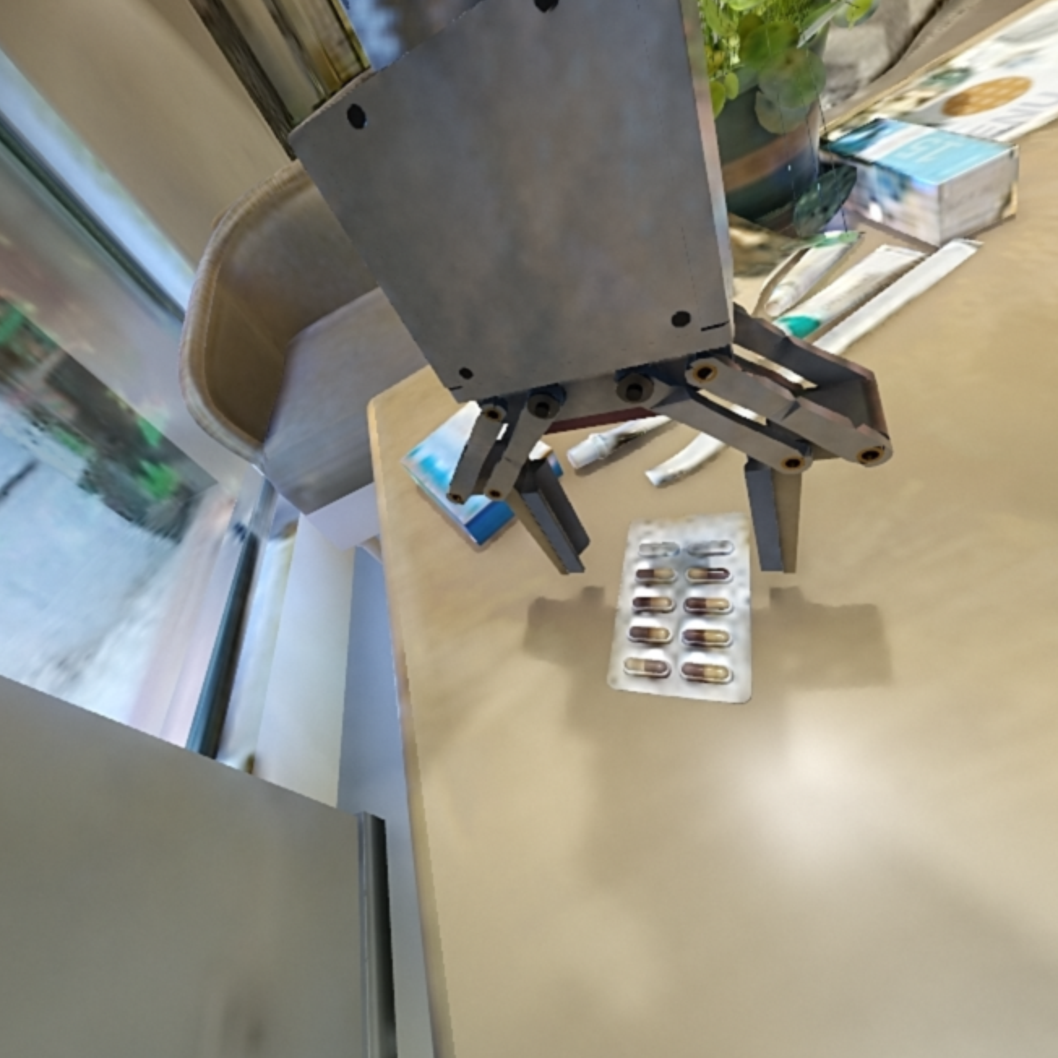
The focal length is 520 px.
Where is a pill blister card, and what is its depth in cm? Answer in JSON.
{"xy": [683, 627], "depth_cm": 24.3}
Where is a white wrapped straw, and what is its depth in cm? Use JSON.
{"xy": [928, 273], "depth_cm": 30.4}
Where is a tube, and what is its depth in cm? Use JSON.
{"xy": [805, 275], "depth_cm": 34.1}
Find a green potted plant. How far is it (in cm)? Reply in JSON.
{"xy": [750, 86], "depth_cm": 34.7}
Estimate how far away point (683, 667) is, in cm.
22.7
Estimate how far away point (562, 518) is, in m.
0.24
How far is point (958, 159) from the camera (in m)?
0.30
